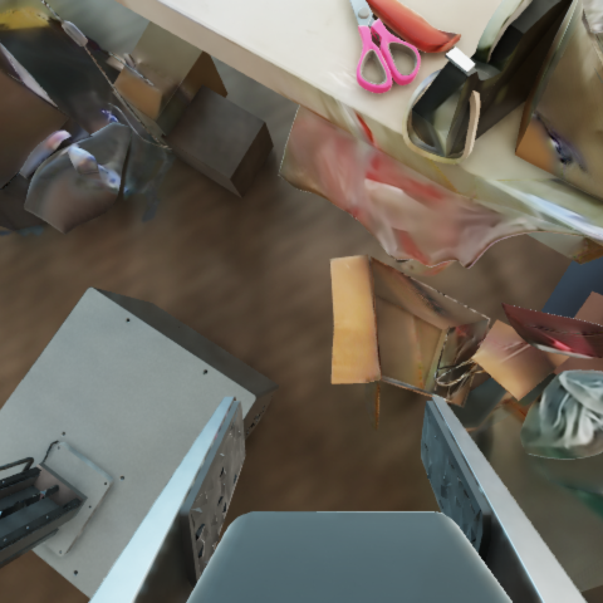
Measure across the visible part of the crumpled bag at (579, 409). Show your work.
Physical size ≈ 16.4 cm
Edges: (579, 370), (579, 458)
Apparent size = 458 − 370 = 88 px
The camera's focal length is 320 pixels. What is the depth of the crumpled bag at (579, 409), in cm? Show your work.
Depth = focal length × physical size / apparent size = 320 × 16.4 / 88 = 59.6 cm
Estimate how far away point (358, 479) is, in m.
1.048
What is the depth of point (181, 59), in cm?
110.5
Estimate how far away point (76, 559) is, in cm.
74.5
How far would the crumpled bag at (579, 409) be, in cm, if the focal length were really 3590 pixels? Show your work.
Depth = focal length × physical size / apparent size = 3590 × 16.4 / 88 = 669.0 cm
